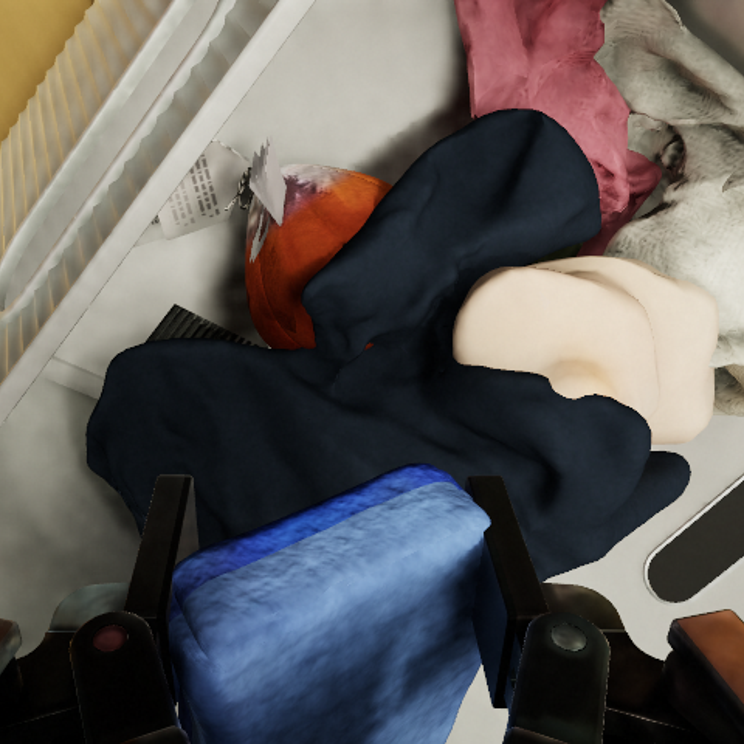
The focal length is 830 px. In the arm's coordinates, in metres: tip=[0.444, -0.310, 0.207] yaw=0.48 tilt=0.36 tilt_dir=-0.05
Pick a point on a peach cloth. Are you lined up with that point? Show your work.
Peach cloth: at (533, 309)
Going straight down, the gripper lands at: (156, 128)
Gap right in the picture ≈ 0.100 m
Gap up in the picture ≈ -0.029 m
Picture right, in the arm's axes = (cos(yaw), sin(yaw)) = (cos(0.48), sin(0.48)) = (0.887, 0.462)
Picture up, in the arm's axes = (-sin(yaw), cos(yaw)) = (-0.462, 0.887)
Move = gap right × picture right + gap up × picture up = 0.100 × (0.887, 0.462) + (-0.029) × (-0.462, 0.887) = (0.102, 0.020) m
Goal = tip + move = (0.444, -0.310) + (0.102, 0.020) = (0.546, -0.290) m
Length of the move = √(0.102² + 0.020²) = 0.104 m
Lined up (within 0.02 m)? 0.104 ≥ 0.02, so no
